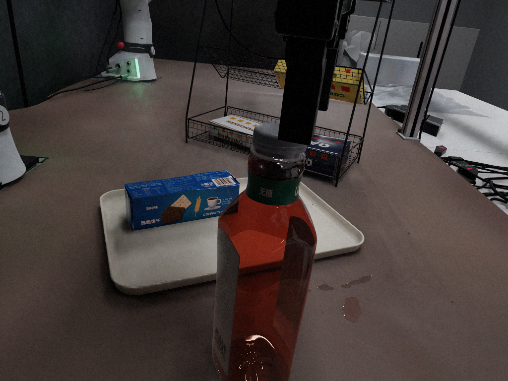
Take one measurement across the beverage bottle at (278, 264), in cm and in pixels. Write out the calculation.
Real size: about 8.0 cm
Endpoints: (216, 261), (312, 266)
Size in the image = sqrt((312 - 216)^2 + (266 - 261)^2) = 96 px
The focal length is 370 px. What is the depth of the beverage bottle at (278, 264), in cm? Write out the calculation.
Depth = focal length * real size / size in the image = 370 * 8.0 / 96 = 30.8 cm
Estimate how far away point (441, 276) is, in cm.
54.1
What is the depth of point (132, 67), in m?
1.526
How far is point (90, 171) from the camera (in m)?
0.737
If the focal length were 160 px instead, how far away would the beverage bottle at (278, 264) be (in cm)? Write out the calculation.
Depth = focal length * real size / size in the image = 160 * 8.0 / 96 = 13.3 cm
